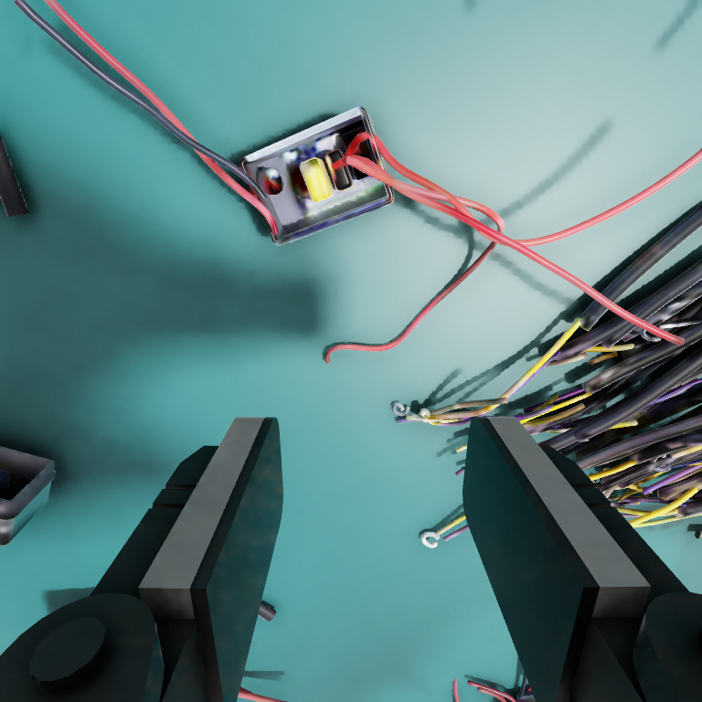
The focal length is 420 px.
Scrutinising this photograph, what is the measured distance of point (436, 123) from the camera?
5.34 inches

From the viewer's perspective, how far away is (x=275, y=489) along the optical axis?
0.074 m

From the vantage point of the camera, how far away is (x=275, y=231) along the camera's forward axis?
0.123 m

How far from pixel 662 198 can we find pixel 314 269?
123 millimetres

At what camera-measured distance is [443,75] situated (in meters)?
0.131

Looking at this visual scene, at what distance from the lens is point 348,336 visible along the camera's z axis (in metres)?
0.160

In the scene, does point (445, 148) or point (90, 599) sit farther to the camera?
point (445, 148)

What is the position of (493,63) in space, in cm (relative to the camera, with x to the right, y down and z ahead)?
(4.4, -8.9, 13.0)

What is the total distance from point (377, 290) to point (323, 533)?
11.4cm

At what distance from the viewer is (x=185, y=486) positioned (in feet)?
0.201

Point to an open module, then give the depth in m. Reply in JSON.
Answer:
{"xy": [296, 172], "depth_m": 0.134}

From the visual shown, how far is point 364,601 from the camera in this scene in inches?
8.16

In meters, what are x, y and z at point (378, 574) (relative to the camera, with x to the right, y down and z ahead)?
(0.013, 0.107, 0.201)

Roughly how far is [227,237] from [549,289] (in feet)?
0.388

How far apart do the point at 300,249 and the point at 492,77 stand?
3.21 inches

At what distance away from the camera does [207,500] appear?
0.171 ft

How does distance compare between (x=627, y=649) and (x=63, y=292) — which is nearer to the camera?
(x=627, y=649)

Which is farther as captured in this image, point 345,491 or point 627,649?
point 345,491
